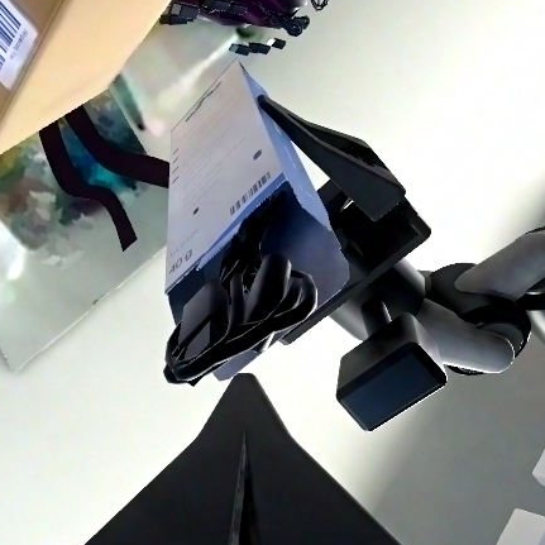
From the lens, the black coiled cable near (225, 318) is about 13 cm away.
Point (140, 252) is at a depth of 80 cm.
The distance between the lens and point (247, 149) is 21 cm.
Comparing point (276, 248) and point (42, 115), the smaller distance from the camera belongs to point (276, 248).
